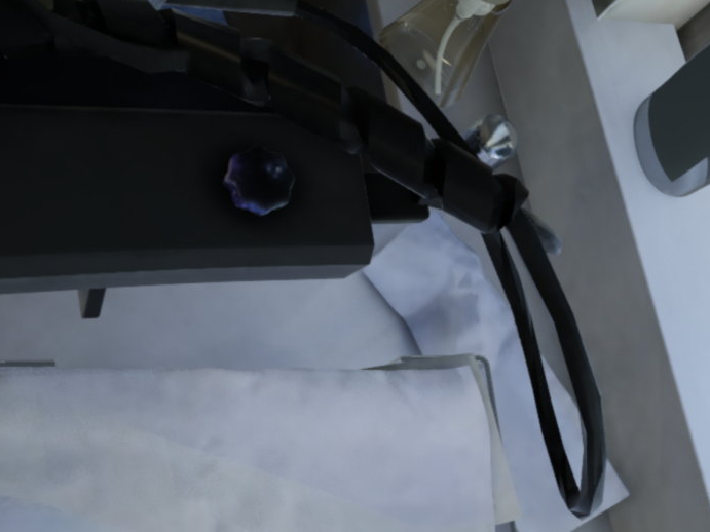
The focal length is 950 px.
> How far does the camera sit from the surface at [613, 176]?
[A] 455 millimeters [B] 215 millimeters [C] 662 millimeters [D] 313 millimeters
[C] 662 millimeters
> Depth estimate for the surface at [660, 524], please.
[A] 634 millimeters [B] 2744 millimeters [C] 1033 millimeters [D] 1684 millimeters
[A] 634 millimeters
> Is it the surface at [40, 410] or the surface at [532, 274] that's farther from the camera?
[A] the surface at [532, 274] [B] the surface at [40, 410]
[B] the surface at [40, 410]
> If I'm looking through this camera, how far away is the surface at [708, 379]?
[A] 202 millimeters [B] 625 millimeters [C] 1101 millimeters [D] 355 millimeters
[B] 625 millimeters
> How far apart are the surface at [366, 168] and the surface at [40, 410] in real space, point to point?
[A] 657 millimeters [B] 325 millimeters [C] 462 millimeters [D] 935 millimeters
[C] 462 millimeters
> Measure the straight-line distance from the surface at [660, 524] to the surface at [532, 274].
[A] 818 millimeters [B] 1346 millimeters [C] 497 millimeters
[C] 497 millimeters
